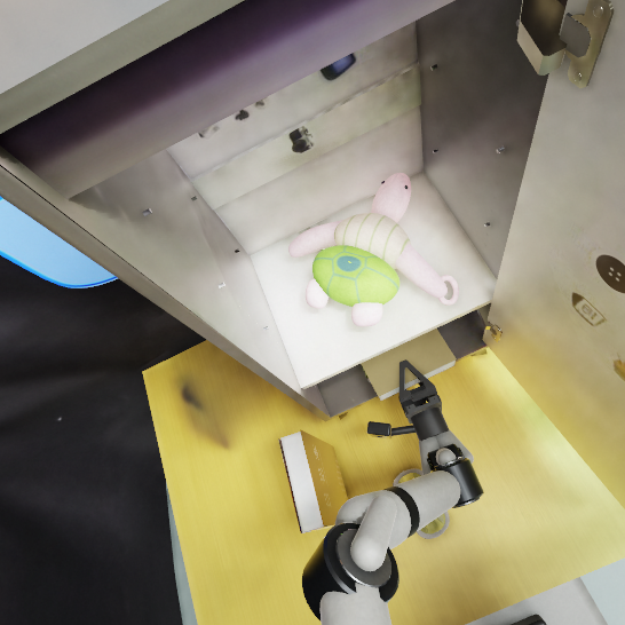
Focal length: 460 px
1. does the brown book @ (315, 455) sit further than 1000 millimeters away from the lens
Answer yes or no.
no
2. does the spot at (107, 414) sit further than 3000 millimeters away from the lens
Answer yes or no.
no
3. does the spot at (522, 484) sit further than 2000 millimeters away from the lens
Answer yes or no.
no
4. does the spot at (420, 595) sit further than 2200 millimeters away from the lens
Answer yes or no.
no
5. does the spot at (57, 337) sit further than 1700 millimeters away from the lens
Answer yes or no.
no
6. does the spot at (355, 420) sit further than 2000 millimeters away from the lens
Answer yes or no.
no
